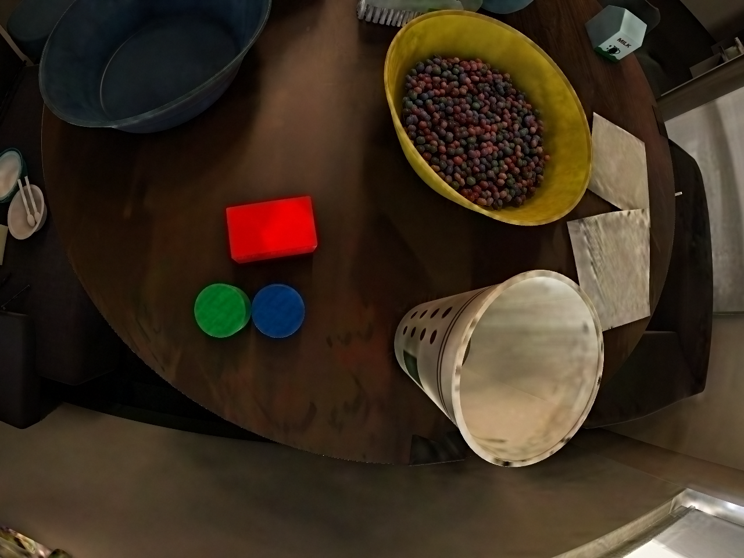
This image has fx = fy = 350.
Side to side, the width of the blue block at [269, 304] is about 31 mm.
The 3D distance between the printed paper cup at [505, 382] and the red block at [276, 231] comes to 169 mm.
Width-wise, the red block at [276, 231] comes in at 52 mm.
